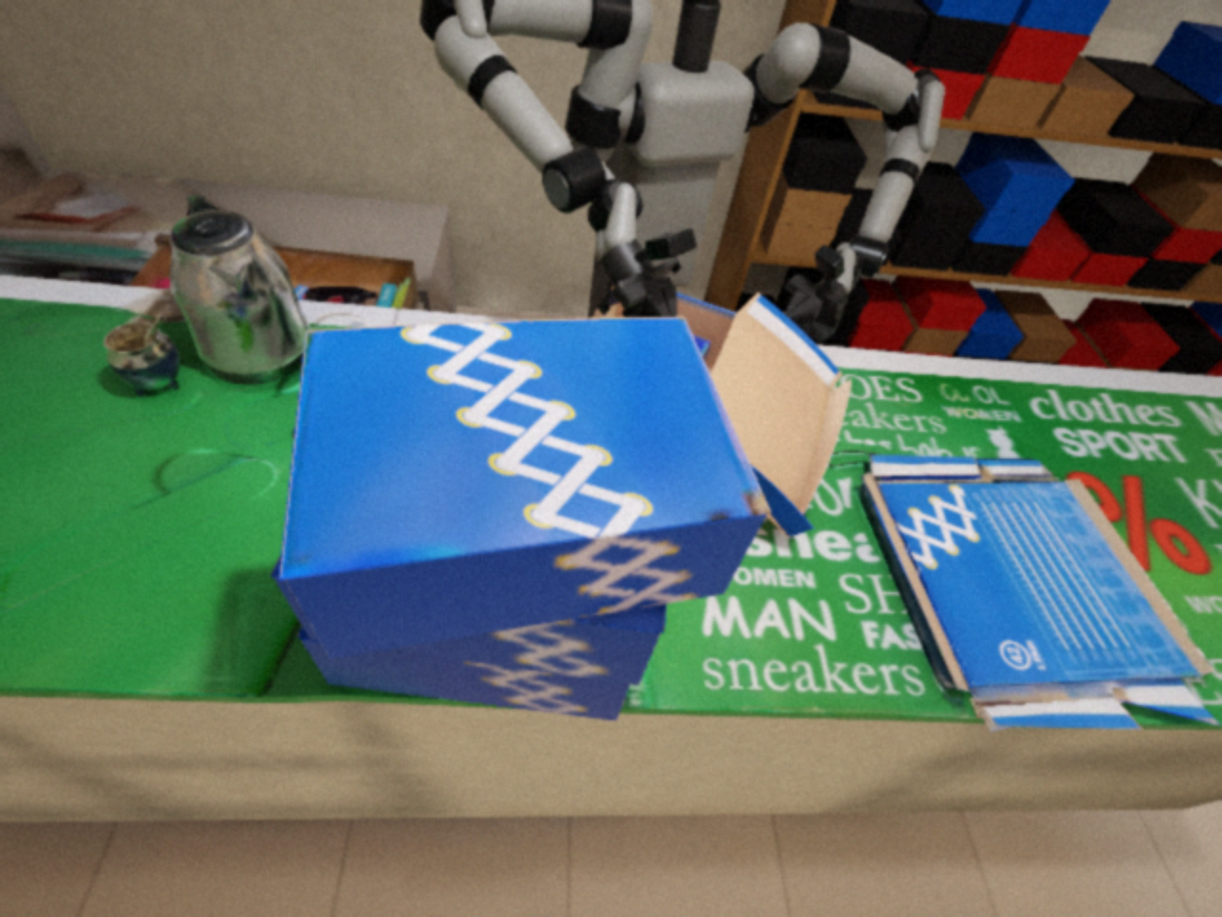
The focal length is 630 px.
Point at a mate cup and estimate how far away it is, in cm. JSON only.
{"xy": [140, 367], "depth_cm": 85.4}
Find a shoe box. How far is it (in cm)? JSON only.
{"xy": [434, 476], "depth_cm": 42.8}
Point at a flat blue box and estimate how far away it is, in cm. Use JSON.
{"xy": [1045, 625], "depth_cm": 81.1}
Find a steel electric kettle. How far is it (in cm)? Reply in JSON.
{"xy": [226, 283], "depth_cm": 82.6}
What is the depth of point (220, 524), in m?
0.789
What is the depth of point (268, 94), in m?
2.009
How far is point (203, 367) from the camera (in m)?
0.951
